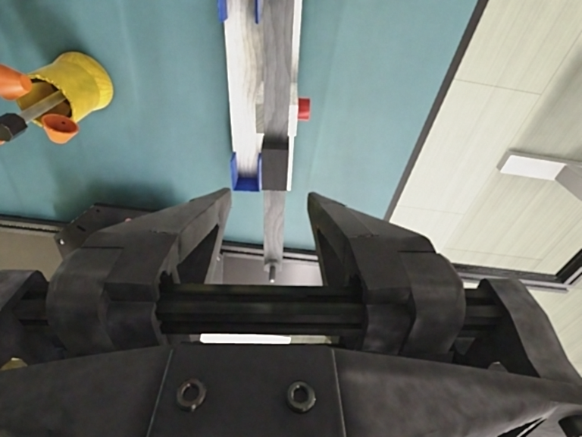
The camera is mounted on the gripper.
What is the true 3D distance from the rotor @ column 9, row 129 to point column 4, row 262 (mm)? Just the number. Answer: 371
How far does the camera sit from the rotor @ column 9, row 129 (mm)? Just the number. Answer: 212
Looking at this photo, what's the depth of point column 374, row 237 (mm)? Just the number. Answer: 96
Give the depth of point column 581, row 195 relative to the camera. [mm] Just the number. Answer: 1075
From the camera's point of view, which is nearer: point column 4, row 262 or point column 121, row 136? Answer: point column 121, row 136
